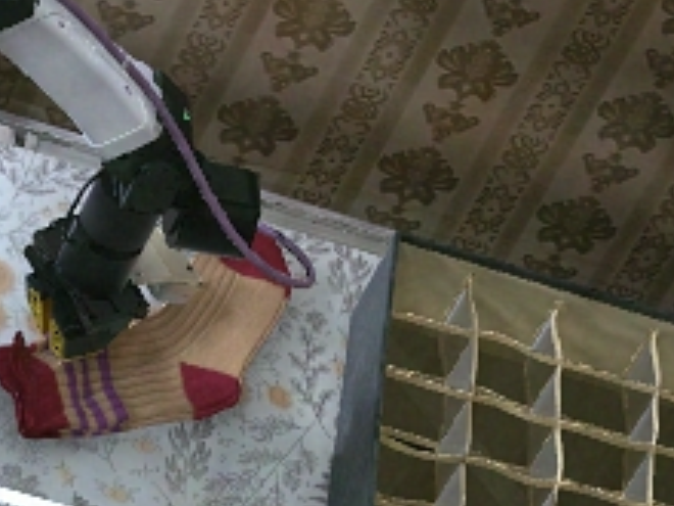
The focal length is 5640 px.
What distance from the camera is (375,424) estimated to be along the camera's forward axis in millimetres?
4370

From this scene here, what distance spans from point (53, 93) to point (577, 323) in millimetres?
606

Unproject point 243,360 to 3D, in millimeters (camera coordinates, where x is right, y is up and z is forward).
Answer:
(-74, -85, 4489)

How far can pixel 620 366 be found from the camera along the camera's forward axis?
4.606m

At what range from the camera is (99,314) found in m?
4.329

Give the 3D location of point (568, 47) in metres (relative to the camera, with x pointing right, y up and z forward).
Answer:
(0.187, 0.166, 4.558)

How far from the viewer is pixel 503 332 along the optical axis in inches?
180.53

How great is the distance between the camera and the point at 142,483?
14.412 ft

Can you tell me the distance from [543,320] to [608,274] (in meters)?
0.199

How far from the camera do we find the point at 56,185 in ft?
14.955

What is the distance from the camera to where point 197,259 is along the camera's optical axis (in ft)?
14.903

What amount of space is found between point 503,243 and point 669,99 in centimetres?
22.6

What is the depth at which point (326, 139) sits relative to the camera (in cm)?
466.0

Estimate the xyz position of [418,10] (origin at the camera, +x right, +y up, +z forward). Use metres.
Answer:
(0.065, 0.195, 4.541)

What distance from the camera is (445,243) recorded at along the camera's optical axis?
4.742 metres
